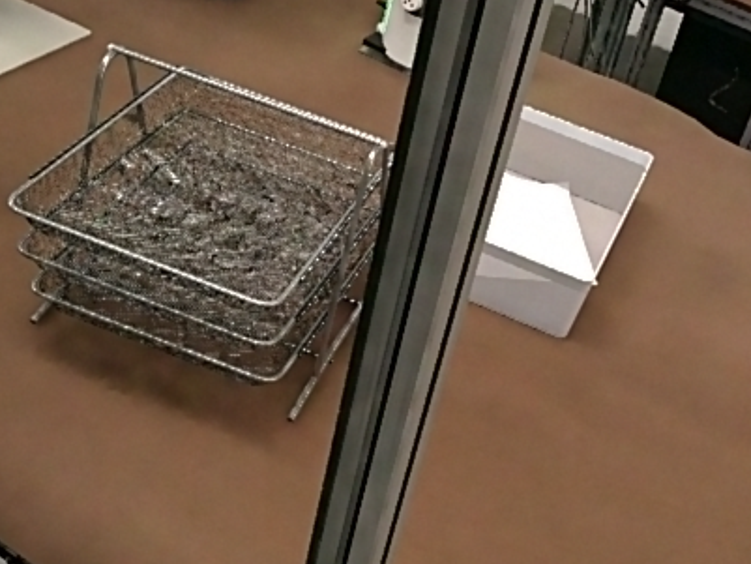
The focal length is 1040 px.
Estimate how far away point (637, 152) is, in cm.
142.8
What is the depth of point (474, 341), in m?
1.20
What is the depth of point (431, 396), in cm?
59.0
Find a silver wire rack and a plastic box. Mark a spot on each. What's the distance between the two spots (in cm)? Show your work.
Silver wire rack: pixel (135, 257), depth ~ 90.9 cm
Plastic box: pixel (517, 285), depth ~ 120.4 cm
Gap across the image ~ 33.4 cm
Depth gap = 120.4 - 90.9 = 29.5 cm
Distance = sqrt(gap across the image**2 + depth gap**2) = sqrt(33.4**2 + 29.5**2) = 44.6 cm
